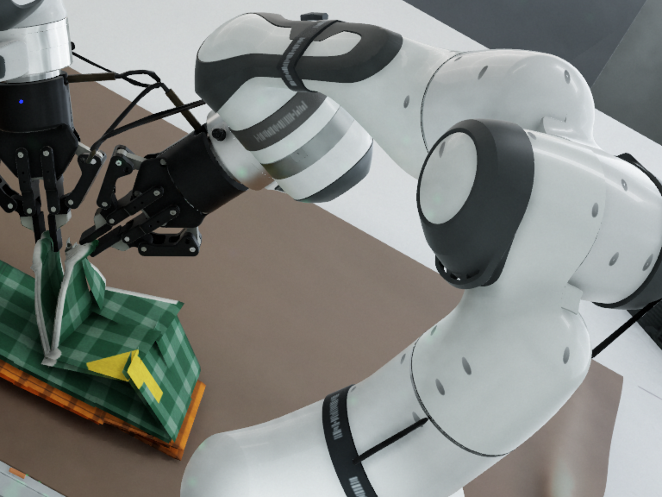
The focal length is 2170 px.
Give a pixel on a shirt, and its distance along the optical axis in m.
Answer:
[103, 336], 2.124 m

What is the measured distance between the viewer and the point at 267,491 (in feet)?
5.462

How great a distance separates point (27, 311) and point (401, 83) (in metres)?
0.593

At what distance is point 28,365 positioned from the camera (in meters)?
2.083

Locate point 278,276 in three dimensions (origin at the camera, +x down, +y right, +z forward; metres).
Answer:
(0.032, -0.060, 2.507)

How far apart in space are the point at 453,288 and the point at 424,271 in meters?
0.042

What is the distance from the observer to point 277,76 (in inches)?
71.56

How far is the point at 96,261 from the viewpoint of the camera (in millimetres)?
2344

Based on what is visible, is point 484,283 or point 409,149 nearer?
point 484,283

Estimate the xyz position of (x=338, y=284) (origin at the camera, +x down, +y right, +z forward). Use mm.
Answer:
(42, 9, 2560)

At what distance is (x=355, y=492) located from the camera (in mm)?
1651

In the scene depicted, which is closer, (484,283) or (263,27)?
(484,283)

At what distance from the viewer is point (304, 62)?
1.786 m

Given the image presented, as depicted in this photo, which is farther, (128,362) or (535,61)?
(128,362)

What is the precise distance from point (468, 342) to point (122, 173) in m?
0.588

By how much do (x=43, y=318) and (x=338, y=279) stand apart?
1.786 feet

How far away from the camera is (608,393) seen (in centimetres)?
266.4

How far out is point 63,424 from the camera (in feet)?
6.816
